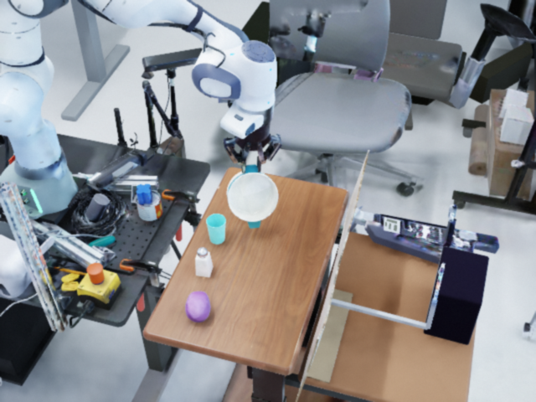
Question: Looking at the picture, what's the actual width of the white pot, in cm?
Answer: approximately 13cm

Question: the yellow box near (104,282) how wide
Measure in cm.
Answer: approximately 9cm

